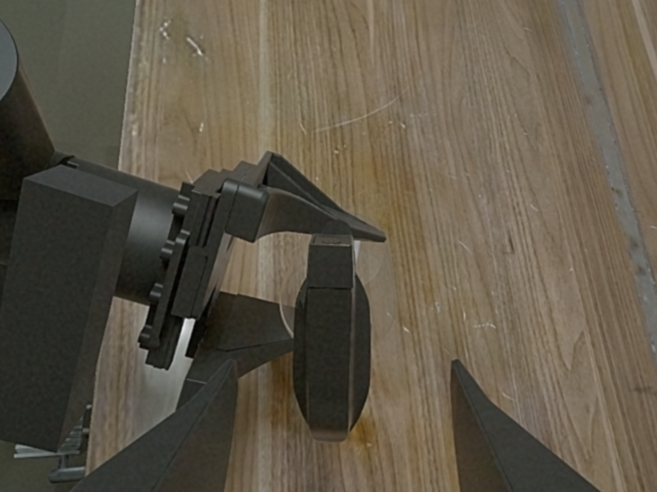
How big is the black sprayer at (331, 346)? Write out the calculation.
Physical size: about 9.0 cm
Edges: (330, 442), (334, 220)
Size in the image = sqrt((334 - 330)^2 + (442 - 220)^2) = 222 px
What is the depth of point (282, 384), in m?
0.405
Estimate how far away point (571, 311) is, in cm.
49.5
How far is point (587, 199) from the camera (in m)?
0.549
